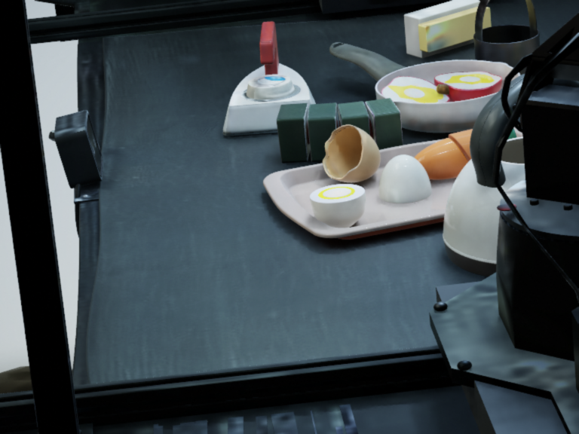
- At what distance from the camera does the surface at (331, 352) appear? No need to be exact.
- The depth is 1.4 metres.
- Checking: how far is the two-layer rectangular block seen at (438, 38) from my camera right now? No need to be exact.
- It's roughly 2.0 metres from the lens.
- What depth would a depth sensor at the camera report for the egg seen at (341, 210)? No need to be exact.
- It's 1.6 metres away.
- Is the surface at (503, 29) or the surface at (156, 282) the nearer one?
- Going with the surface at (156, 282).
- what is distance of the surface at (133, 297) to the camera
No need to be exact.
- Around 1.5 metres.
